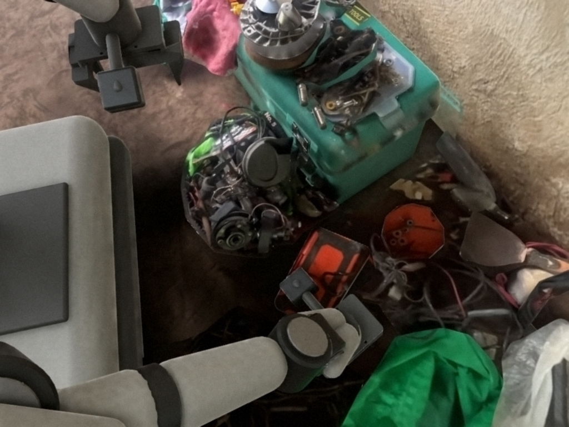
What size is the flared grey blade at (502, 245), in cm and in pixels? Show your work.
True size ≈ 9.6 cm
Edges: (465, 233), (526, 254)
Size in the image = √((526 − 465)² + (254 − 233)²) = 65 px
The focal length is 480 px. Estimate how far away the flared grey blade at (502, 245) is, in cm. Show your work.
Distance = focal length × true size ÷ size in the image = 480 × 9.6 ÷ 65 = 70.9 cm
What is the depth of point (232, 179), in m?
0.799
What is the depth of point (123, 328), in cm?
67.4
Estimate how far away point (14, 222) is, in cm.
64.9
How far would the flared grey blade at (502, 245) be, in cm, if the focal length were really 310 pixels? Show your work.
Distance = focal length × true size ÷ size in the image = 310 × 9.6 ÷ 65 = 45.8 cm
